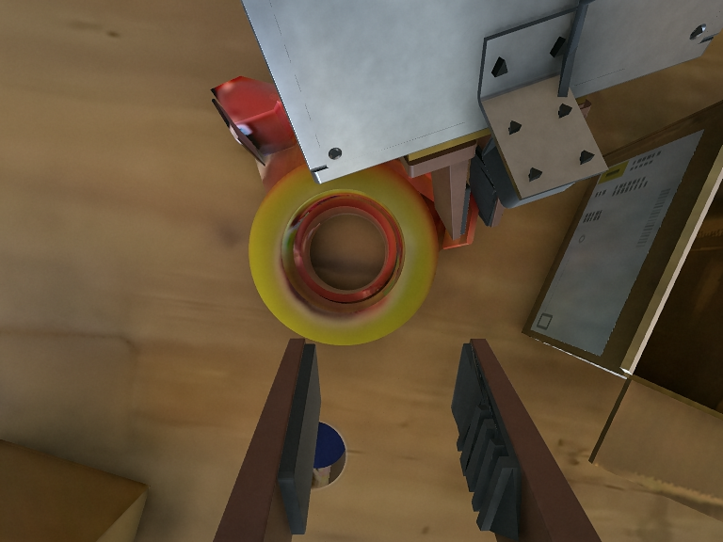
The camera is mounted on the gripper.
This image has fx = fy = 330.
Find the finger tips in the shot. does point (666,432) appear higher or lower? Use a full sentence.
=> Point (666,432) is lower in the shot.
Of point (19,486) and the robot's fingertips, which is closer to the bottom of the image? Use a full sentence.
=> Point (19,486) is closer to the bottom edge than the robot's fingertips.
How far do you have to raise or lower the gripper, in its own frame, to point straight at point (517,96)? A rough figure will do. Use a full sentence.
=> The up/down offset of point (517,96) from the tool axis, in the tool frame, is 7 centimetres up.
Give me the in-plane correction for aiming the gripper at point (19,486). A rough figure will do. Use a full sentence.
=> Lining up the fingers on point (19,486) means moving them 23 centimetres to the left and 16 centimetres down.
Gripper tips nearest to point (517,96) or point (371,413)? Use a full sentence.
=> In the comparison of point (517,96) and point (371,413), the gripper's nearest is point (517,96).
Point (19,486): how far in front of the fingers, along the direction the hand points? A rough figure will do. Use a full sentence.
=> The axial distance from the jaws to point (19,486) is 4 centimetres.
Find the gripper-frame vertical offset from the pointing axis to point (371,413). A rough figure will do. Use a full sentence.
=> The up/down move of the end effector in its own frame that lines it up with point (371,413) is 14 centimetres down.
